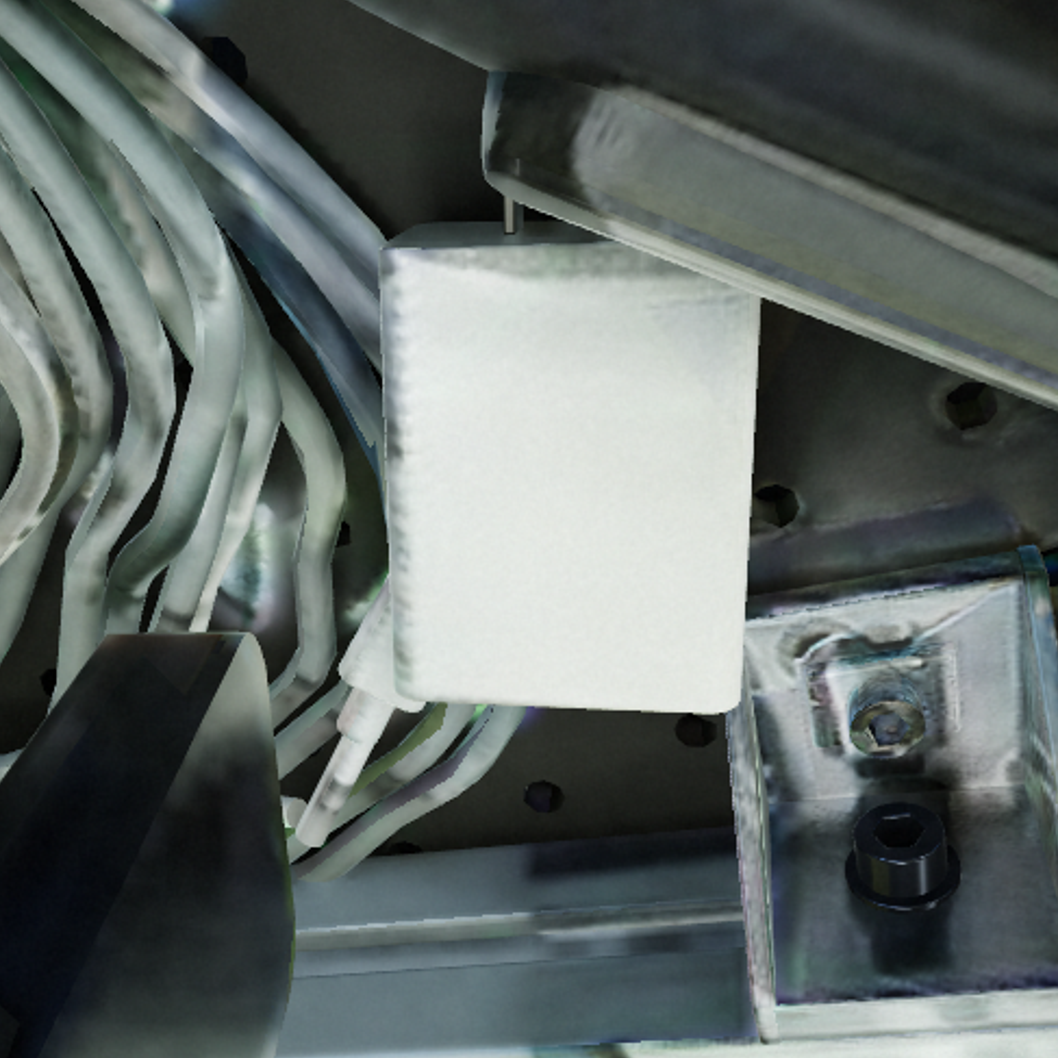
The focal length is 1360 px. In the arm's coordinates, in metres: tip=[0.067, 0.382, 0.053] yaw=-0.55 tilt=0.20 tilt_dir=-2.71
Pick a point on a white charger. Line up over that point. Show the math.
White charger: pixel (529, 385)
Going straight down, the gripper lands at: (712, 352)
Gap right in the image ~ -0.018 m
Gap up in the image ~ -0.004 m
Image right, in the arm's axes = (cos(yaw), sin(yaw)) = (cos(-0.55), sin(-0.55)) = (0.853, -0.523)
Image up, in the arm's axes = (-sin(yaw), cos(yaw)) = (0.523, 0.853)
Move = gap right * image right + gap up * image up = -0.018 * (0.853, -0.523) + (-0.004) * (0.523, 0.853) = (-0.017, 0.006) m
Goal = tip + move = (0.067, 0.382) + (-0.017, 0.006) = (0.050, 0.388) m
Length of the move = sqrt((-0.017)**2 + 0.006**2) = 0.018 m
Already lined up (within 0.02 m)? 0.018 < 0.02, so yes
